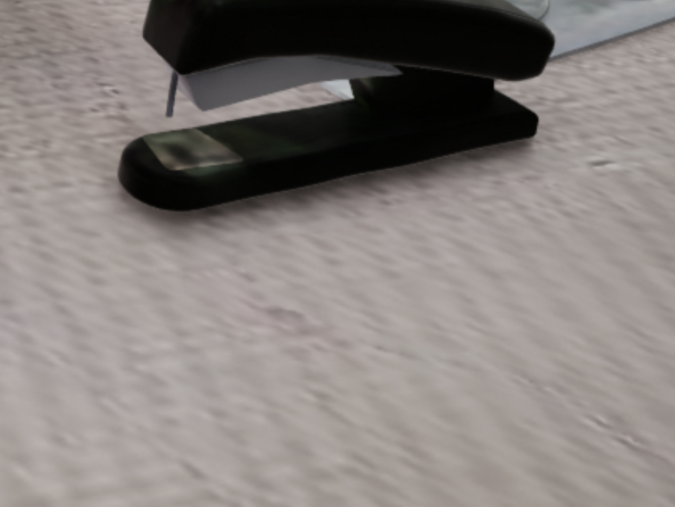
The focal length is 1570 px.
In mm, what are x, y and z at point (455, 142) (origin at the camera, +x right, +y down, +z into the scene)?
(32, -30, 427)

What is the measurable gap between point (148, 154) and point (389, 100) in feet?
0.233

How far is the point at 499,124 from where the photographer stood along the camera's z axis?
0.434 meters

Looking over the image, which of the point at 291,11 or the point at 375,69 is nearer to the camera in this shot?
the point at 291,11

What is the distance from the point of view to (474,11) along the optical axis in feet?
1.336

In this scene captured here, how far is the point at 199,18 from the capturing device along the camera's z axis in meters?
0.362

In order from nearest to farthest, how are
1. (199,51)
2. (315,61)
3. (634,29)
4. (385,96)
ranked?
(199,51) → (315,61) → (385,96) → (634,29)

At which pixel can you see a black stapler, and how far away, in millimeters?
[462,40], 409 millimeters

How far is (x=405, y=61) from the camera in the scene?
402 mm

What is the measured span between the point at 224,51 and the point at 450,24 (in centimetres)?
6.7

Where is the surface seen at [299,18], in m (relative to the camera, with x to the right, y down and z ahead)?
(-0.009, -0.056, 0.375)

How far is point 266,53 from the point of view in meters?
0.375

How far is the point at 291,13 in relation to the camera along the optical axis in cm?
37.3

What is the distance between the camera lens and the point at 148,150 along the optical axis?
0.393 metres

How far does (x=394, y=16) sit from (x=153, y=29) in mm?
60

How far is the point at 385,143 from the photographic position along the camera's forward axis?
41.3 centimetres

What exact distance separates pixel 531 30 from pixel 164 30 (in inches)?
4.15

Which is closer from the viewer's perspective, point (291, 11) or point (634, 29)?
point (291, 11)
